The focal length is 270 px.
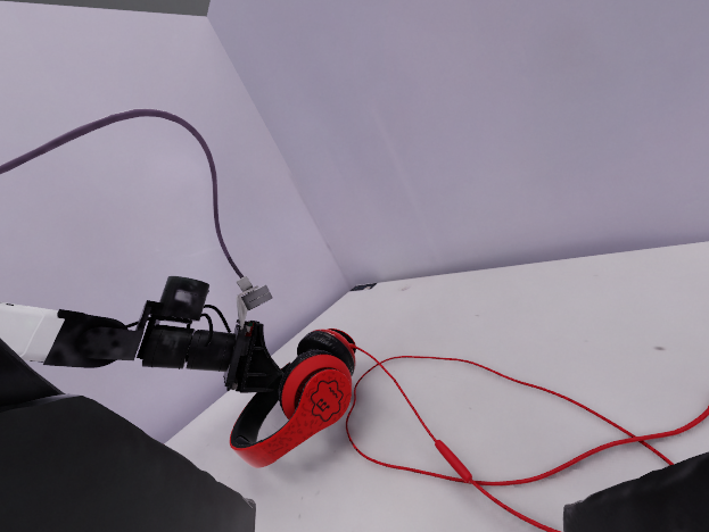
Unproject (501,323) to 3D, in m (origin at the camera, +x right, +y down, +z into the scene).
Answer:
(0.223, 0.089, 0.403)

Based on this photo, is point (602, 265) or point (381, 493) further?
point (602, 265)

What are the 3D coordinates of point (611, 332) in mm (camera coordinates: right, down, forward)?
(291, 77, 300)

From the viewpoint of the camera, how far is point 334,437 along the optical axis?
14.07 inches

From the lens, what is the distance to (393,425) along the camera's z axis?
328mm

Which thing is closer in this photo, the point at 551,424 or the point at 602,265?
the point at 551,424

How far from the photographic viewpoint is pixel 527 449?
0.772ft

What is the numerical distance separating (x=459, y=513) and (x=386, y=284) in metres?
0.61

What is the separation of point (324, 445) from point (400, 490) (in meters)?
0.13

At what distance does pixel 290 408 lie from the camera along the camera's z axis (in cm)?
30.0

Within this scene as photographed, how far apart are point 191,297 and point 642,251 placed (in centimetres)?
66.7

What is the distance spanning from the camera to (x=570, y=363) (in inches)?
11.43

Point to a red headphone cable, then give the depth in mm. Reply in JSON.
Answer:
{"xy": [456, 465], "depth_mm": 222}

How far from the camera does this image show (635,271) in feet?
1.21

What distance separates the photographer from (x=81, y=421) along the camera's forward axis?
0.084 feet

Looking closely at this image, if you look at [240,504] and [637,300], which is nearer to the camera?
[240,504]

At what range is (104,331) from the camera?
1.031 feet

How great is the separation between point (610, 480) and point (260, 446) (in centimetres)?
30.7
